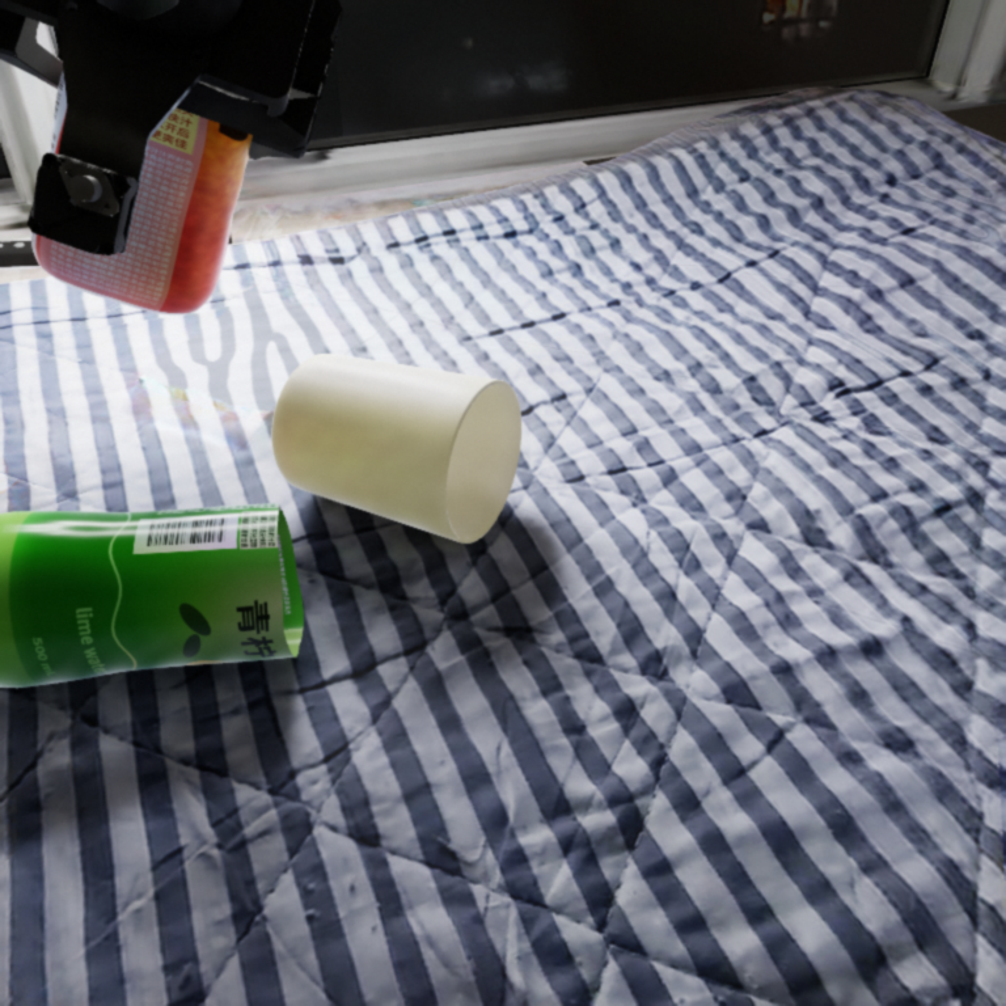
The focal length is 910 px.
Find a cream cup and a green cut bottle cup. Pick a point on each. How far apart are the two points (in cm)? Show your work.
Cream cup: pixel (332, 434), depth ≈ 39.0 cm
Green cut bottle cup: pixel (212, 604), depth ≈ 32.4 cm
Gap across the image ≈ 7.2 cm
Depth gap = 39.0 - 32.4 = 6.6 cm
Distance = √(gap across the image² + depth gap²) = √(7.2² + 6.6²) = 9.8 cm
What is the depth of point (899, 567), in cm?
40.6
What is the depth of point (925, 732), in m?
0.339
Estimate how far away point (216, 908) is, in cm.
28.4
